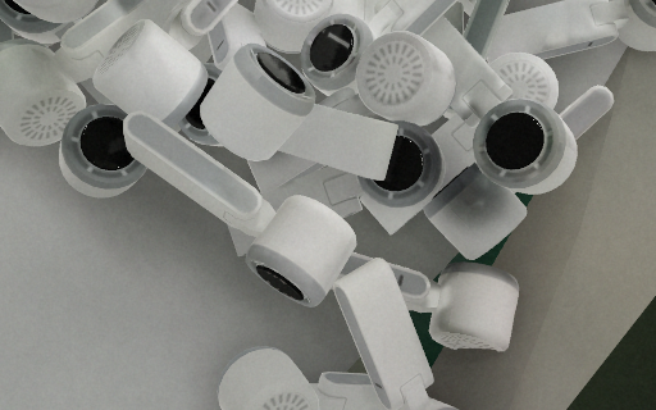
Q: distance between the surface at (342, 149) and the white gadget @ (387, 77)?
Roughly 5.6 centimeters
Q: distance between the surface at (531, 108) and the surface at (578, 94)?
Roughly 14.3 centimeters
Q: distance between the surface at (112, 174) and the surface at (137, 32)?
Roughly 9.4 centimeters
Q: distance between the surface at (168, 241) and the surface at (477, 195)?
Roughly 23.4 centimeters
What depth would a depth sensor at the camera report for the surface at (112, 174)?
Roughly 40.5 centimeters
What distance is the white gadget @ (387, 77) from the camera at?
Roughly 39.7 centimeters
